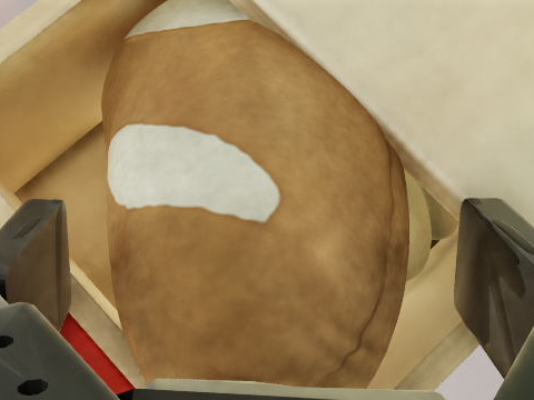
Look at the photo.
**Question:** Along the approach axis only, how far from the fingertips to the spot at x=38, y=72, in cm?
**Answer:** approximately 3.0 cm

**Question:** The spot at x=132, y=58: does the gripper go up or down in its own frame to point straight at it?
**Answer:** up

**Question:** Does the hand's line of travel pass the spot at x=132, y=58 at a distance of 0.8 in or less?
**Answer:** no

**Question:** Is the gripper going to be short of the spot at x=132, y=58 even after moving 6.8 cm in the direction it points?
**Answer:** no

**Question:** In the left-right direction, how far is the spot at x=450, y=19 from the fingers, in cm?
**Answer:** right by 3.8 cm

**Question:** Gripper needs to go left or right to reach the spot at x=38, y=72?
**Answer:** left

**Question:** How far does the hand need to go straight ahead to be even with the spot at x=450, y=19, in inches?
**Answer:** approximately 0.5 in

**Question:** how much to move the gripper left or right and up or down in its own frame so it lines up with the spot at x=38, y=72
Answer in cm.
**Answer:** left by 4.9 cm; up by 2.8 cm

